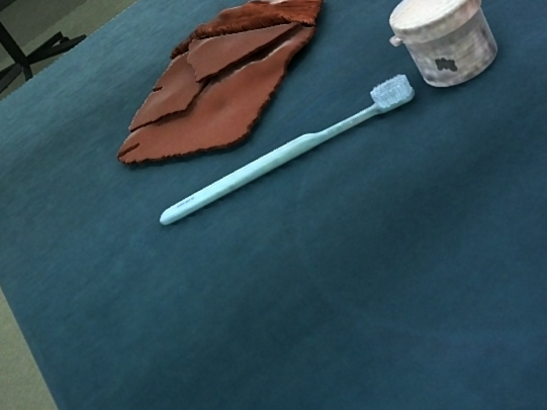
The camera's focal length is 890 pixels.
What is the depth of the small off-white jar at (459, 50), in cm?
52.1
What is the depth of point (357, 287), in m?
0.435
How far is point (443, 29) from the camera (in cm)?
51.2
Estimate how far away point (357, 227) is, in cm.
47.4
